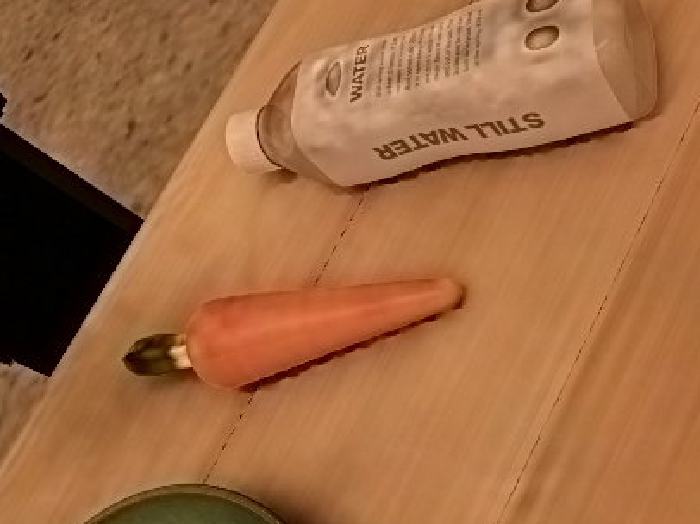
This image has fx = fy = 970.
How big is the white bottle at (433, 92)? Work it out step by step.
True size ≈ 18.9 cm
Endpoints: (260, 140), (653, 33)
Apparent size = sqrt((653 - 260)^2 + (140 - 33)^2) = 407 px
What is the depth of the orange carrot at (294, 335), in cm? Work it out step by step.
True size ≈ 3.4 cm
Endpoints: (280, 291), (303, 361)
Apparent size = sqrt((303 - 280)^2 + (361 - 291)^2) = 74 px
Distance from the camera = focal length * true size / apparent size = 970 * 3.4 / 74 = 44.6 cm
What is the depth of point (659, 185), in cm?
40.5
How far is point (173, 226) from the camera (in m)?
0.556
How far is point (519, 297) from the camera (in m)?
0.415
